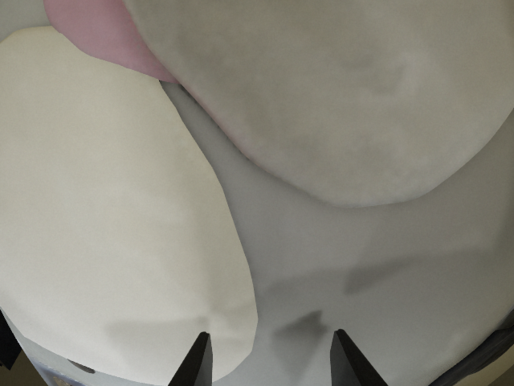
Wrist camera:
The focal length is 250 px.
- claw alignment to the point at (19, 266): left 11.5 cm, up 1.4 cm
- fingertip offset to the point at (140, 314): left 4.9 cm, up 0.2 cm, forward 1.0 cm
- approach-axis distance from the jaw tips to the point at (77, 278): 0.5 cm
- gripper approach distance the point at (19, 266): 0.7 cm
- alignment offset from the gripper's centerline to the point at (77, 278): left 7.2 cm, up 1.6 cm
